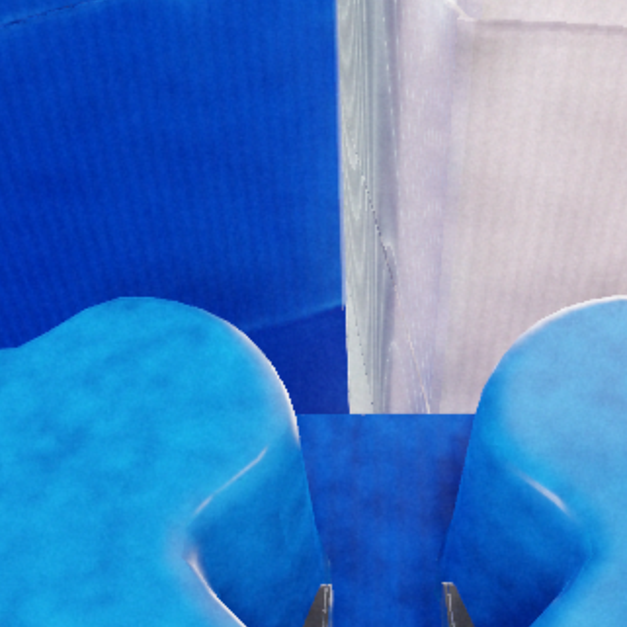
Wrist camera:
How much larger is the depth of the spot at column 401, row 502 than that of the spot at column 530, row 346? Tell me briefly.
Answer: Estimated 1.6 inches.
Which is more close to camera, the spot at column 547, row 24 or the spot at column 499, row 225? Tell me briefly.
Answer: Looks like the spot at column 547, row 24.
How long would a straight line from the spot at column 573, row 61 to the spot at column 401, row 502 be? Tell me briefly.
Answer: Somewhere around 5.0 inches.
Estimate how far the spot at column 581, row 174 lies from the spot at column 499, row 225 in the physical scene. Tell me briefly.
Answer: 1.2 inches
